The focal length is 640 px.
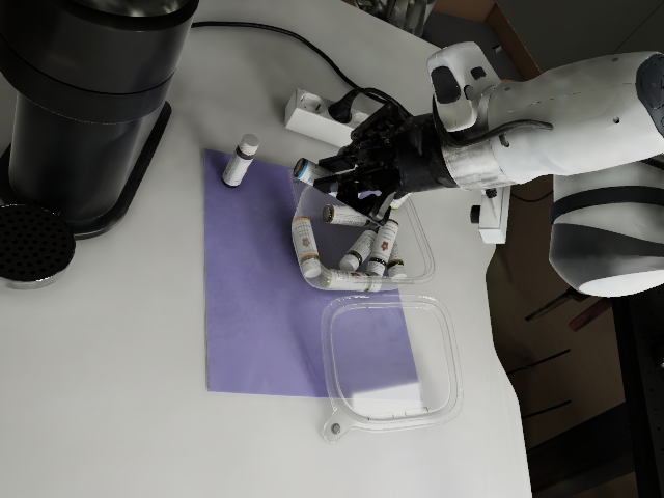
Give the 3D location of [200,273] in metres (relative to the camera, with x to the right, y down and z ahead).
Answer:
(-0.147, 0.027, 0.716)

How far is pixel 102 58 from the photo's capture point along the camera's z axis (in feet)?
1.501

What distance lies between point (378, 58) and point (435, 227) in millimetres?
368

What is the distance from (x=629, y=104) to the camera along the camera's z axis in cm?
45.5

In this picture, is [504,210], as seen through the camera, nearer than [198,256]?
Yes

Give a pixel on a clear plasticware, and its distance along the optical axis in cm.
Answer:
(375, 390), 71.0 cm

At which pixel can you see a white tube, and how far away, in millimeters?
[310,172], 695 millimeters

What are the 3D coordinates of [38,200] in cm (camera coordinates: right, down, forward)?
(-29.1, -4.8, 63.5)

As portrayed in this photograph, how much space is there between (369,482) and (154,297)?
11.72 inches

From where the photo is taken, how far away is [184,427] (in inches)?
24.01

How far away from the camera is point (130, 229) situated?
706 millimetres

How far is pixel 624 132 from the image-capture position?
1.519 feet

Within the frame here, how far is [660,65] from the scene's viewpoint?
46.3cm

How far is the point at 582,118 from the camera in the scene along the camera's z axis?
47.3 centimetres

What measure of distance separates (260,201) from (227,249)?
95mm

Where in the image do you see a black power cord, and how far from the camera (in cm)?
[374, 90], 87.6 cm

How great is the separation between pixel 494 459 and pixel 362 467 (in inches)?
7.12

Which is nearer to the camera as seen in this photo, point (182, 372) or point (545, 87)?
point (545, 87)

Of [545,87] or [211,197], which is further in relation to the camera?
[211,197]

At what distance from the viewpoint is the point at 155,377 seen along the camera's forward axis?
0.625 metres
